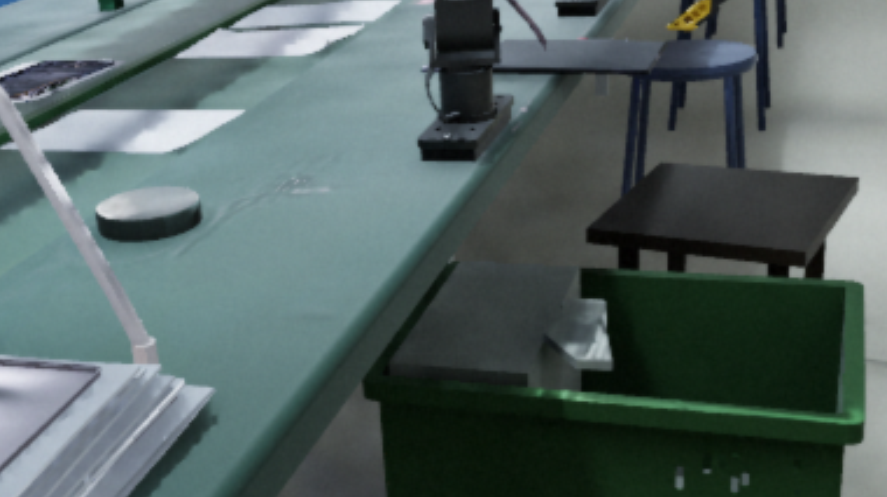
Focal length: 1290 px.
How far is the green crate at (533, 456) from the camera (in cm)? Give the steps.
Physical size ≈ 53.6 cm
Edge pixels: (364, 393), (842, 466)
Apparent size = √((842 − 364)² + (466 − 393)²) = 484 px
Distance = focal length × physical size / apparent size = 1290 × 53.6 / 484 = 142.9 cm
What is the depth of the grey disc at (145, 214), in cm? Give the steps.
Physical size ≈ 11.0 cm
Edge pixels: (95, 223), (200, 205)
Apparent size = √((200 − 95)² + (223 − 205)²) = 107 px
Distance = focal length × physical size / apparent size = 1290 × 11.0 / 107 = 132.6 cm
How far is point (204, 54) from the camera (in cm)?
219.1
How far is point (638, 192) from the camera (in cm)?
216.7
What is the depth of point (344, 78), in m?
1.89
